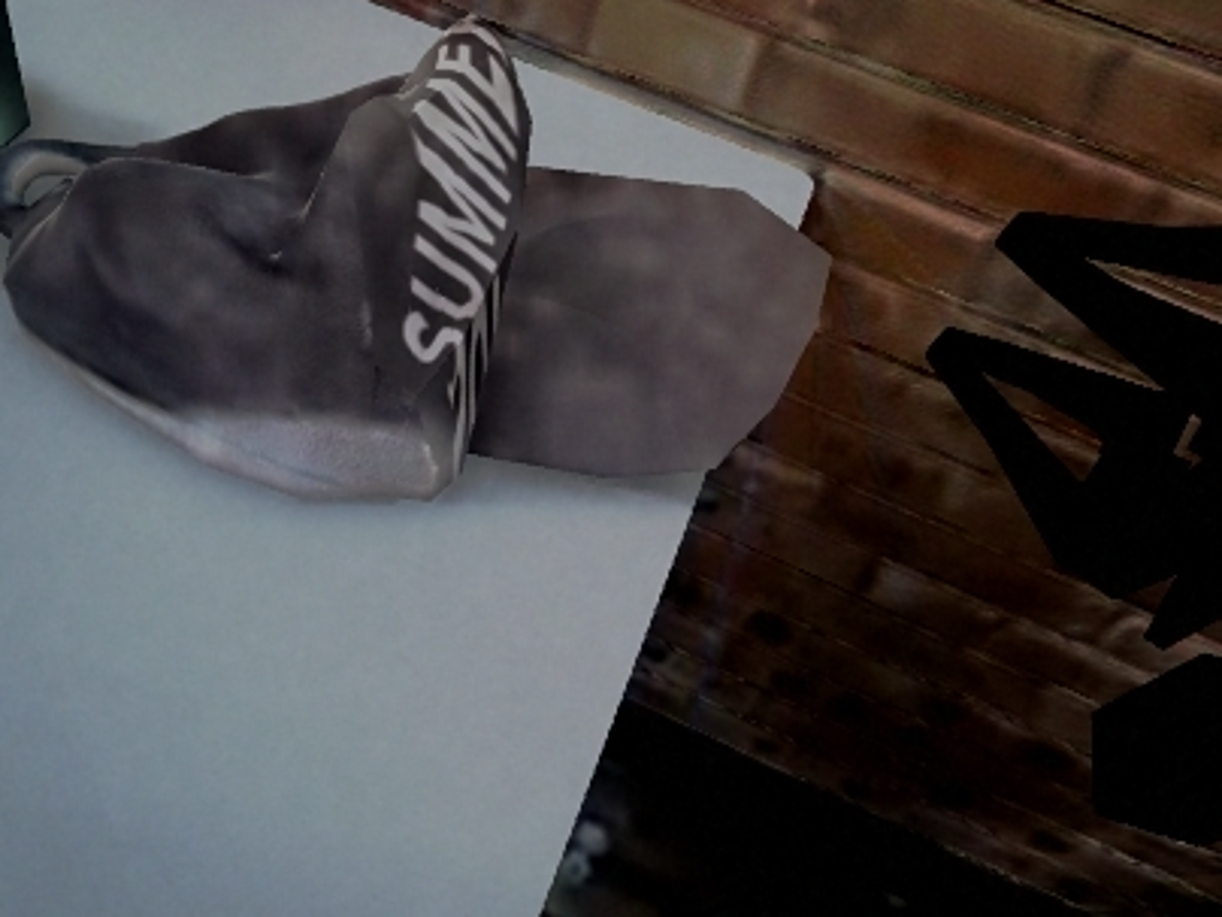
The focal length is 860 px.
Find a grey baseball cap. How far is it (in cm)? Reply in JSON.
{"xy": [346, 240], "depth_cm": 21.3}
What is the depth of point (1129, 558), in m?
0.234
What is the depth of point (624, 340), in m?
0.279
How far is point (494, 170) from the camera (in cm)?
22.3
